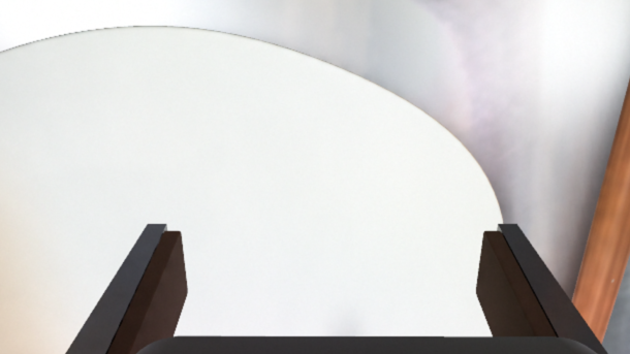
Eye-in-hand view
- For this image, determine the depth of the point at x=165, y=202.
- 13.4 inches.
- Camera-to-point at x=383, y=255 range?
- 14.3 inches.
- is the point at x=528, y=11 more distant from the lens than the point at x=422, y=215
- No.
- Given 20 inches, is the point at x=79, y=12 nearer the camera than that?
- Yes.
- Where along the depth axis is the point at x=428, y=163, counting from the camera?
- 13.2 inches.
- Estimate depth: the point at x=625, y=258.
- 13.6 inches.
